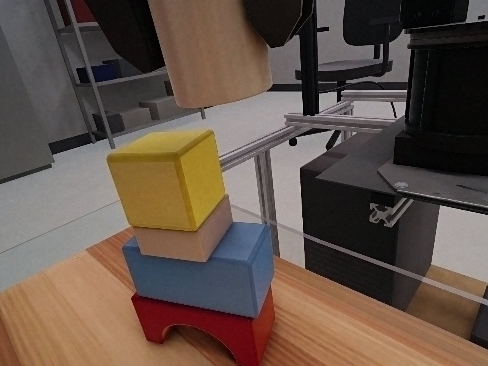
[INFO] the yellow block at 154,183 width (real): 39 millimetres
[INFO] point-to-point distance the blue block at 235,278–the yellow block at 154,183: 47 millimetres
